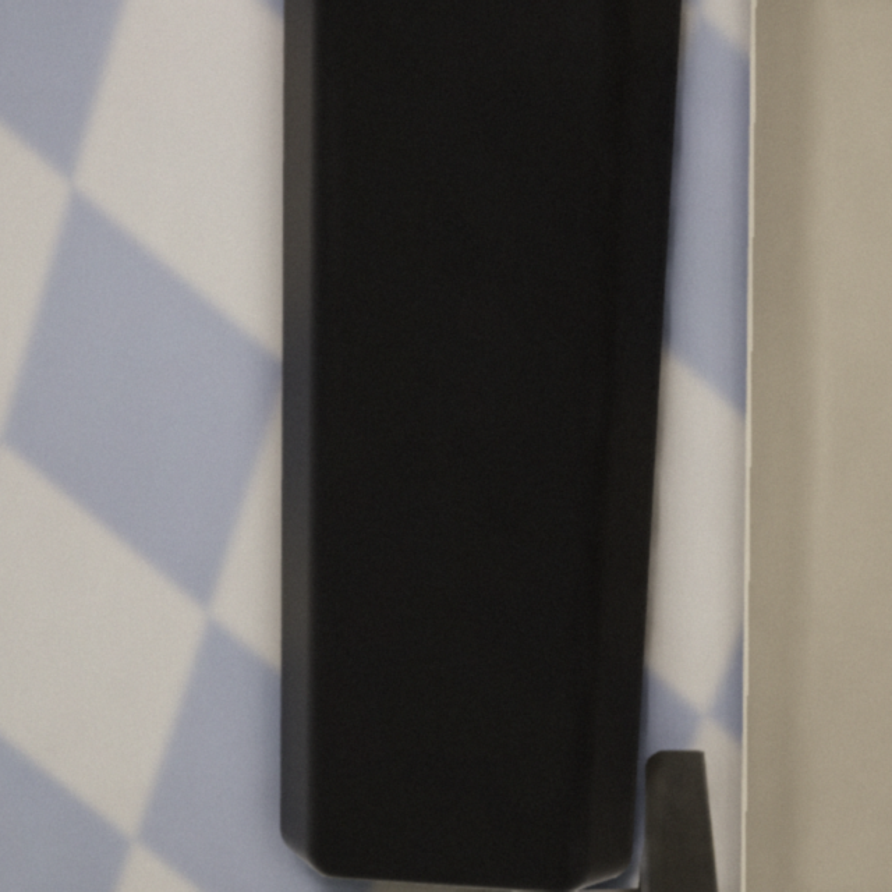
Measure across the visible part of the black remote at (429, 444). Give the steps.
Real span ~ 4.4 cm
Endpoints: (281, 444), (656, 446)
Span in pixels = sqrt((656 - 281)**2 + (446 - 444)**2) = 375 px
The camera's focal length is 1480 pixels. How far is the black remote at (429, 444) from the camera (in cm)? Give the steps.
Distance = focal length * real span / span in pixels = 1480 * 4.4 / 375 = 17.4 cm
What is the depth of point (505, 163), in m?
0.161
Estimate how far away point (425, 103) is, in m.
0.160
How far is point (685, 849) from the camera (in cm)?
13.6
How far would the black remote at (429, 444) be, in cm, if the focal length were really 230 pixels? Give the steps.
Distance = focal length * real span / span in pixels = 230 * 4.4 / 375 = 2.7 cm
